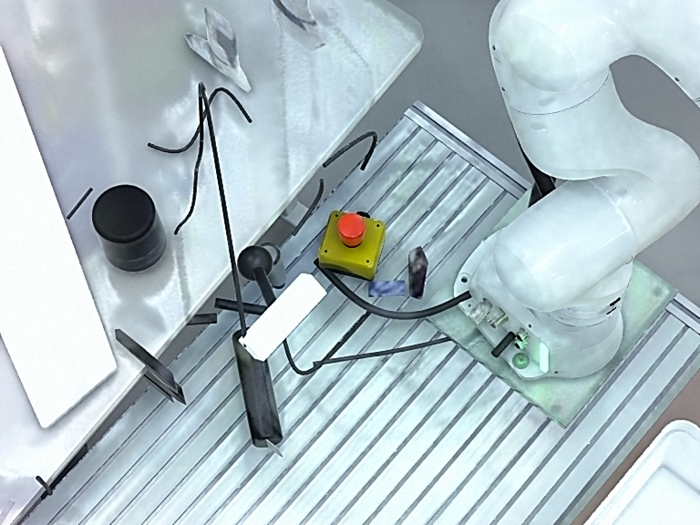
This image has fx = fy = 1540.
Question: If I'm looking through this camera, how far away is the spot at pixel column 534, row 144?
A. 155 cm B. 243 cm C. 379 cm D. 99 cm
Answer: A. 155 cm

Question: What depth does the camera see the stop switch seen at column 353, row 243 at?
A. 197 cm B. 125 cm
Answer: A. 197 cm

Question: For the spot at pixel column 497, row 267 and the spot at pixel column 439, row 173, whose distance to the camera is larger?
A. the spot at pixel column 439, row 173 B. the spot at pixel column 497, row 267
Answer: A. the spot at pixel column 439, row 173

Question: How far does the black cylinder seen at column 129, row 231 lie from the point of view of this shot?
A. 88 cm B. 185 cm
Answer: B. 185 cm

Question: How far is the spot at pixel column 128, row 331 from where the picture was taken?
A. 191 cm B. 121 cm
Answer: A. 191 cm

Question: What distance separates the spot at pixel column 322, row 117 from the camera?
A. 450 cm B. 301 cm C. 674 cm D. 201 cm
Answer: D. 201 cm

